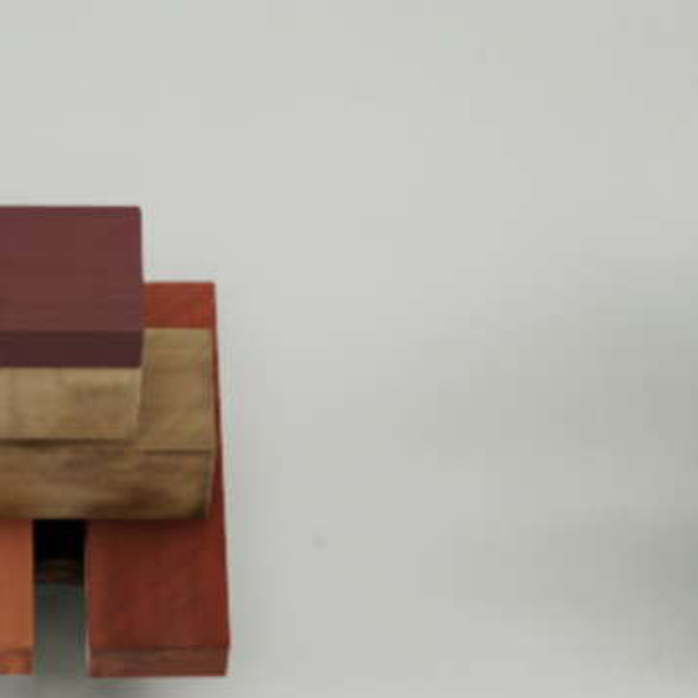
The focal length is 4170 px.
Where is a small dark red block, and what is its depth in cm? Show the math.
Location: (58, 297)
Opposite edges: (67, 206), (67, 367)
Size in the image = 367 - 206 = 161 px
Real size ≈ 3.2 cm
Distance from the camera = focal length × real size / size in the image = 4170 × 3.2 / 161 = 82.9 cm
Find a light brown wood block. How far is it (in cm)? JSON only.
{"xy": [124, 486], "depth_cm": 85.2}
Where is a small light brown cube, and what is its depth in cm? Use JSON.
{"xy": [61, 404], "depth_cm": 82.7}
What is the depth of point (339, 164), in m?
0.96
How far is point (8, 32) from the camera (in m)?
0.98
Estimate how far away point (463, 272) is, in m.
0.95
